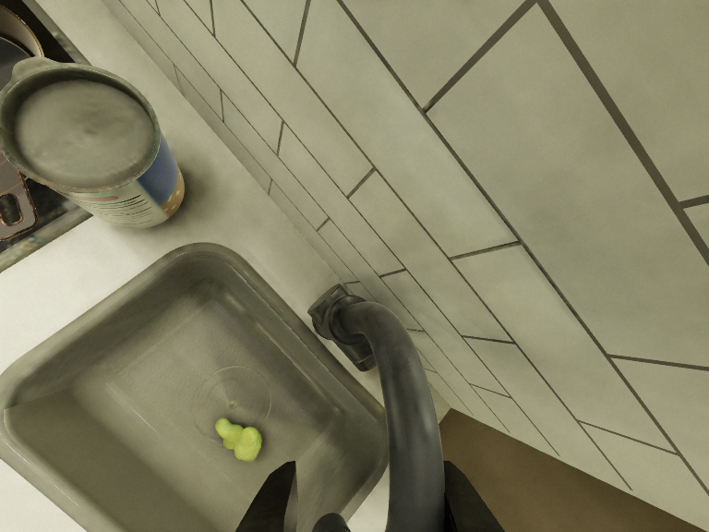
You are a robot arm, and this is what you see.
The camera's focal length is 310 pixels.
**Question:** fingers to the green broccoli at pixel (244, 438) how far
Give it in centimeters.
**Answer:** I'd put it at 17.6 centimeters.

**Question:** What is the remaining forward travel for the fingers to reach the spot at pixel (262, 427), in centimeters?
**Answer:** I'd say 15.1 centimeters.

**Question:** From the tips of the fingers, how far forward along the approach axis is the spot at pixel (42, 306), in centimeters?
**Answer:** The spot at pixel (42, 306): 8.4 centimeters.

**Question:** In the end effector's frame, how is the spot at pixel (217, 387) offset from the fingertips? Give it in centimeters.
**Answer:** Measured from the fingertips in the gripper frame, the spot at pixel (217, 387) lies 12.8 centimeters to the left, 4.6 centimeters down and 14.9 centimeters forward.

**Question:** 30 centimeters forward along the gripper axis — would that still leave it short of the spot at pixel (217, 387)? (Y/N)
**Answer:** N

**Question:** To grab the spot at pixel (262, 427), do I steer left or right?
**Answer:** Left, as far as I can tell.

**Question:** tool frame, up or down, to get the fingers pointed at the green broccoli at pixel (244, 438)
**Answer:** Go down.

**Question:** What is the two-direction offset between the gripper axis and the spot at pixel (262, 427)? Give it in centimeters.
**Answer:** It's 9.0 centimeters to the left and 8.7 centimeters down.

